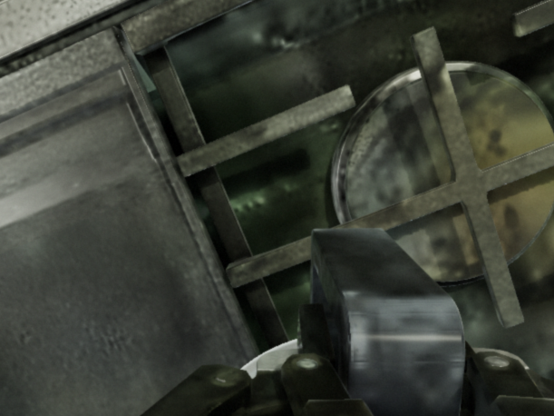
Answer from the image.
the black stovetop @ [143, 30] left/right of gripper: Left
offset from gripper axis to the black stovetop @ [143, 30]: Left 84 mm, then up 97 mm
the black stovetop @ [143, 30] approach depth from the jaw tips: 112 mm
